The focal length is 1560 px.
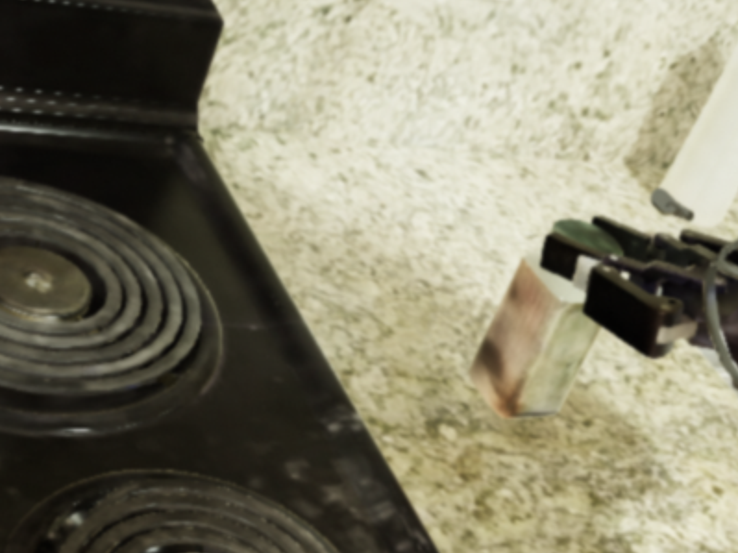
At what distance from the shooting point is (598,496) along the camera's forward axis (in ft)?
3.342

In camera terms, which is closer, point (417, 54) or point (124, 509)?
point (124, 509)

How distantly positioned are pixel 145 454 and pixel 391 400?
0.816 ft

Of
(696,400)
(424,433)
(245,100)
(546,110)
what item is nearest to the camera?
(424,433)

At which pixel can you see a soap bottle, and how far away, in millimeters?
[690,180], 1380 millimeters

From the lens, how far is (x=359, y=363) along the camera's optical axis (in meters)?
1.048

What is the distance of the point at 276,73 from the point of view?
48.45 inches

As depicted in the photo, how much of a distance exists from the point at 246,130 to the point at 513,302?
0.417 m

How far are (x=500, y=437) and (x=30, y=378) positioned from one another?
34.7cm

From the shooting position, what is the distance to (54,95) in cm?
103.6

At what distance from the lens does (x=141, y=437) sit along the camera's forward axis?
82.4 cm

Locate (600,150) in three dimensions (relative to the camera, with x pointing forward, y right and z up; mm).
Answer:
(1432, 213, 116)

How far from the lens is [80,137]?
103.5cm

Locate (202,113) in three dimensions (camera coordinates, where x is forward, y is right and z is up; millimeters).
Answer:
(1227, -130, 127)

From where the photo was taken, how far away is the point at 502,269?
3.995 ft

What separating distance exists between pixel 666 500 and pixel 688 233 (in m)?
0.230

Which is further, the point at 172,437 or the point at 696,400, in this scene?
the point at 696,400

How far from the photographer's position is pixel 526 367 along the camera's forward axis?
2.941ft
